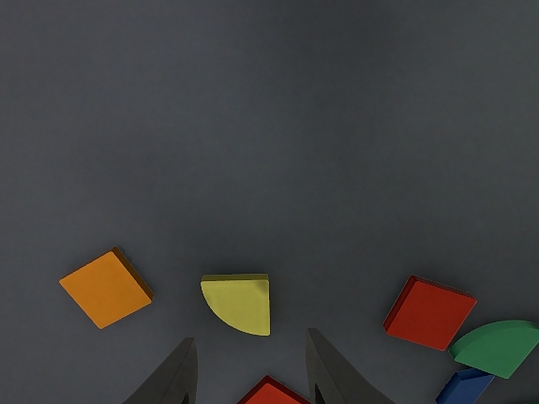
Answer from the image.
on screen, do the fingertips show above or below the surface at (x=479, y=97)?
below
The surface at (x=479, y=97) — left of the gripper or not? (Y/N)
N
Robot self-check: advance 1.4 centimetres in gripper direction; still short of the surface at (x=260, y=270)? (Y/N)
Y
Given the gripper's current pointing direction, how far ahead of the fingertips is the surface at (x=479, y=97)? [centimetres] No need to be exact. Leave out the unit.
3
